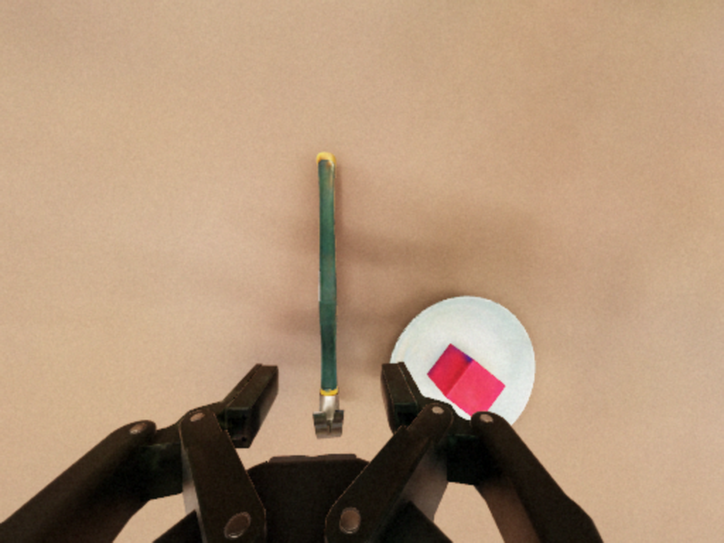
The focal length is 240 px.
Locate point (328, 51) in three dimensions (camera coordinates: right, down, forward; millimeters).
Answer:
(-37, -244, 263)

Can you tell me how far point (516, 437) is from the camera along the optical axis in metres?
0.085

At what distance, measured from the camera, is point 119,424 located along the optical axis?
0.254 m

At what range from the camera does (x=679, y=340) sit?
343 millimetres

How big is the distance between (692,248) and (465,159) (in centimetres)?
36.3

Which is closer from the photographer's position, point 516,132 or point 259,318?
point 259,318

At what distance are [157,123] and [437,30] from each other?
328 mm

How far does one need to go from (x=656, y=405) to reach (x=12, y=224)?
0.815 metres

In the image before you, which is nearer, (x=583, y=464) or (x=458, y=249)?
(x=458, y=249)

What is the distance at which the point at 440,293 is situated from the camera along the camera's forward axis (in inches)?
11.54

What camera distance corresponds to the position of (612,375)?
13.04 inches

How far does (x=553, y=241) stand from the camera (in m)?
0.310

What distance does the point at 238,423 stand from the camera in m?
0.112

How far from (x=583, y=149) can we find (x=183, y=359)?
550 millimetres

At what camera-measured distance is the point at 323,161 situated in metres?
0.238

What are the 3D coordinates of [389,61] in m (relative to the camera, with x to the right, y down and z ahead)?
(0.032, -0.241, 0.272)

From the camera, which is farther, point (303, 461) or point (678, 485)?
point (678, 485)
